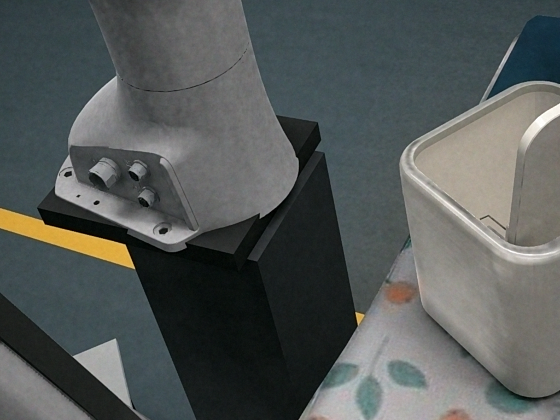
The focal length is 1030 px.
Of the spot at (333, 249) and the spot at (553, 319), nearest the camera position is the spot at (553, 319).
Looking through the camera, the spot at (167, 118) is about 805 mm away.
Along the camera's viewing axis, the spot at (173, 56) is 761 mm out.
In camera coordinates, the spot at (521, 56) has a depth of 990 mm.
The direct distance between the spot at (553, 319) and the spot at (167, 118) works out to 334 mm.
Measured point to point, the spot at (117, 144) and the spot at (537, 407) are 390 mm apart.
